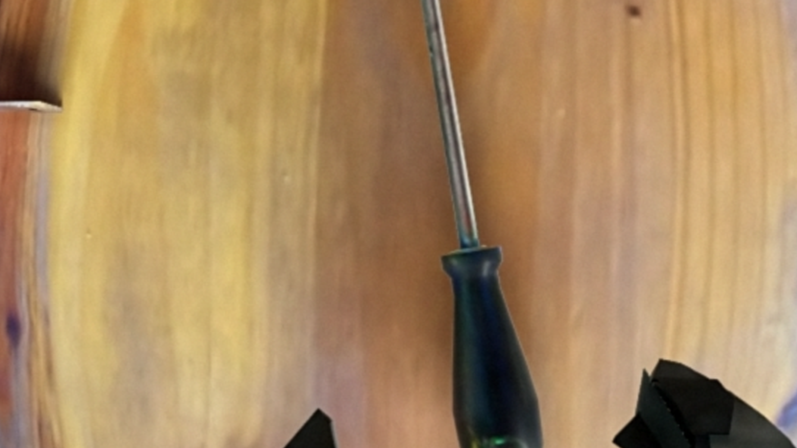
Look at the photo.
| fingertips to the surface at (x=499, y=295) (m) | 0.052 |
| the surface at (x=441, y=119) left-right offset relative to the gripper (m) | left: 0.010 |
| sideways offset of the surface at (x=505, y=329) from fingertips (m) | right: 0.009 |
